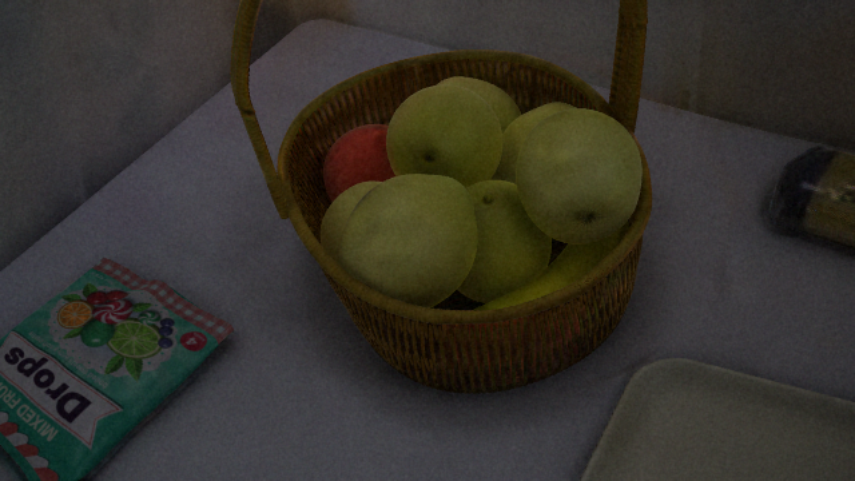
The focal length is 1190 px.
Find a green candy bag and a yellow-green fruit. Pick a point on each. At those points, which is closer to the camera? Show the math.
Green candy bag: pixel (84, 341), depth ≈ 75.5 cm
Yellow-green fruit: pixel (576, 191), depth ≈ 66.6 cm
Depths: 66.6 < 75.5
Answer: yellow-green fruit
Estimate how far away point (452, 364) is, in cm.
68.8
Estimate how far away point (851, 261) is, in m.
0.755
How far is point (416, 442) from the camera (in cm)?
69.5
